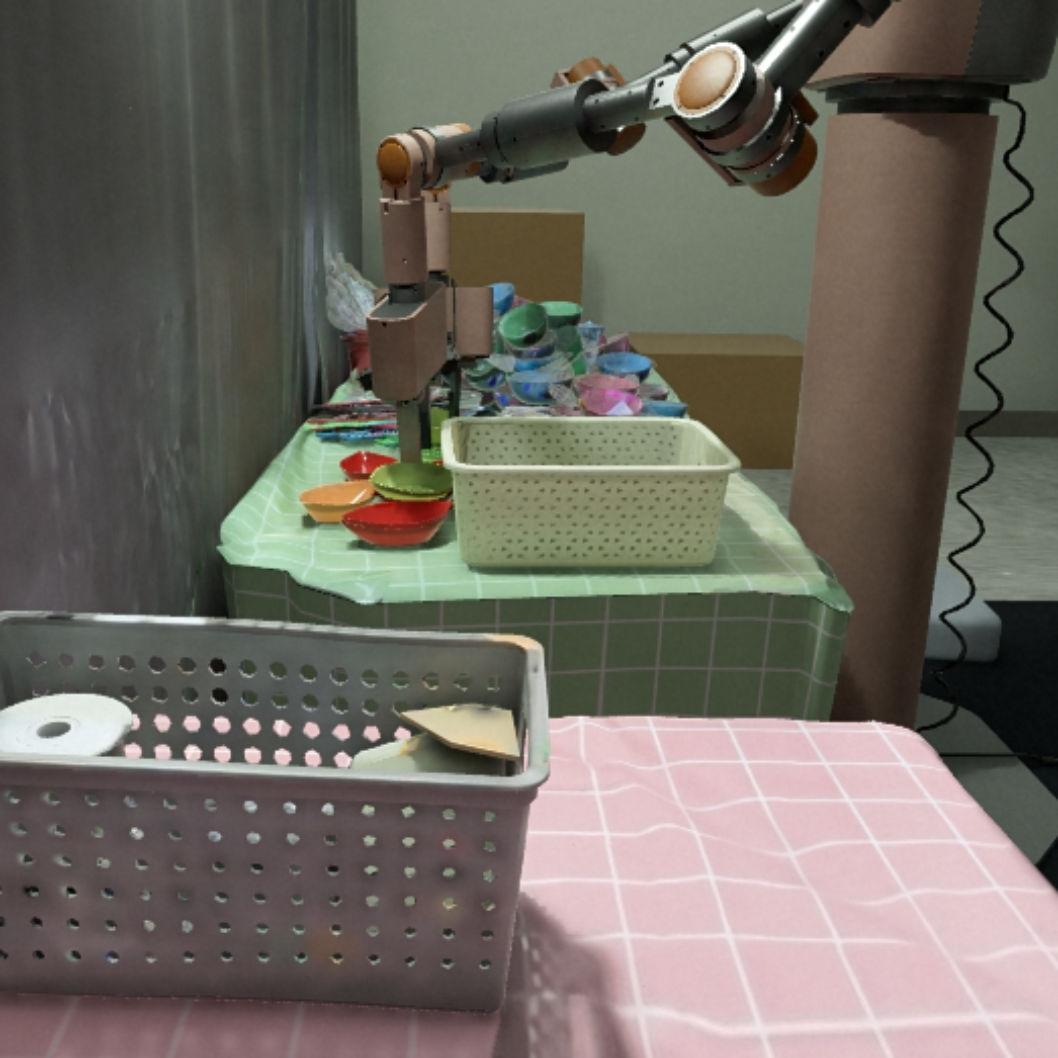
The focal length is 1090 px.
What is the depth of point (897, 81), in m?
1.12
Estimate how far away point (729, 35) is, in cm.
147.5
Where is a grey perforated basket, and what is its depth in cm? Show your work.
Position in the image: (330, 949)
Edges: (181, 999), (197, 617)
Apparent size = sqrt((197 - 181)^2 + (999 - 617)^2) = 382 px
Real size: about 17.7 cm
Distance = focal length * real size / apparent size = 1090 * 17.7 / 382 = 50.5 cm
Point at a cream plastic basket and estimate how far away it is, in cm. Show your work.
Position in the image: (551, 520)
Edges: (453, 491), (726, 491)
Apparent size = 726 - 453 = 273 px
Real size: about 25.1 cm
Distance = focal length * real size / apparent size = 1090 * 25.1 / 273 = 100.2 cm
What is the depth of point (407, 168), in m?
1.02
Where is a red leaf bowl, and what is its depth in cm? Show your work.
Position in the image: (387, 514)
Edges: (347, 513), (444, 513)
Apparent size = 444 - 347 = 97 px
Real size: about 9.7 cm
Distance = focal length * real size / apparent size = 1090 * 9.7 / 97 = 109.0 cm
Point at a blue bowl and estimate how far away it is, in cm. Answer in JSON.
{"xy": [529, 389], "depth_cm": 151.9}
